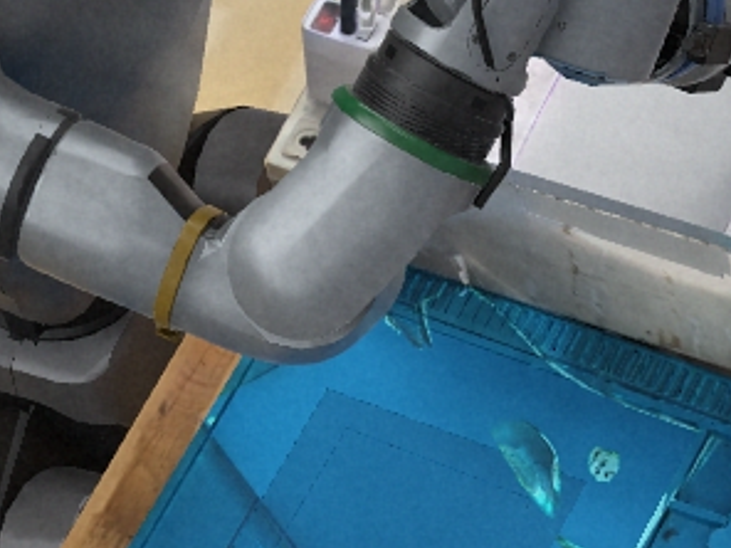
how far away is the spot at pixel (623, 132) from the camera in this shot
About 192 centimeters.

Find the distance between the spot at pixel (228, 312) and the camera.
It's about 172 centimeters away.

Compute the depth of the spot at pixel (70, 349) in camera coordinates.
Estimated at 209 centimeters.

